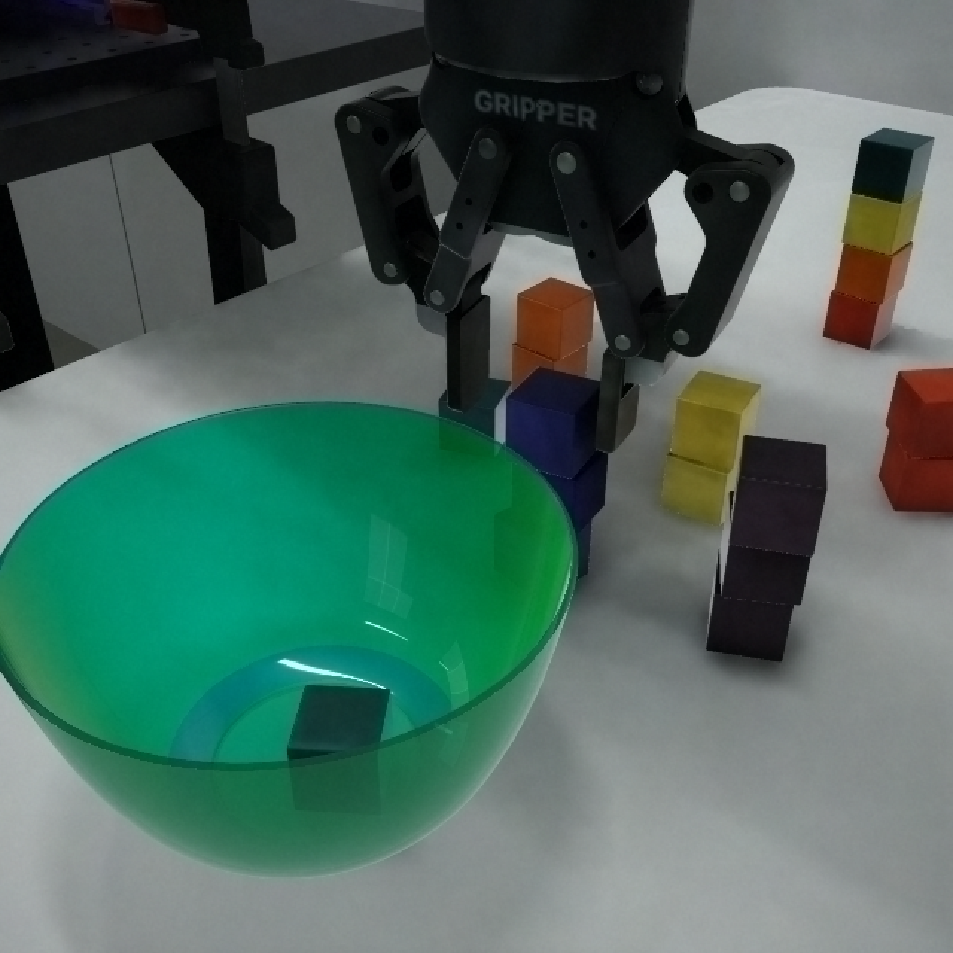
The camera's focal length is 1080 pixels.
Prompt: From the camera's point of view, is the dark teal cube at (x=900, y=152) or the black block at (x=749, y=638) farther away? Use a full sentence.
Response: Of the black block at (x=749, y=638) and the dark teal cube at (x=900, y=152), the camera is farther from the dark teal cube.

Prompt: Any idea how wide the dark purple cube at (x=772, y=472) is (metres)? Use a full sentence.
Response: The real width of the dark purple cube at (x=772, y=472) is roughly 0.026 m.

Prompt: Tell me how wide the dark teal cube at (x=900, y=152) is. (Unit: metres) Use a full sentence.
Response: The span of the dark teal cube at (x=900, y=152) from edge to edge is 0.035 m.

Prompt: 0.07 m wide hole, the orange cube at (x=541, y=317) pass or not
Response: yes

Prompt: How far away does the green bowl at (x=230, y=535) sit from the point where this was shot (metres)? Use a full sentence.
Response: The camera is separated from the green bowl at (x=230, y=535) by 0.354 m.

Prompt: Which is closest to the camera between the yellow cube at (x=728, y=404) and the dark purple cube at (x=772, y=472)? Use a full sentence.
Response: Of the yellow cube at (x=728, y=404) and the dark purple cube at (x=772, y=472), the lower depth value goes to the dark purple cube.

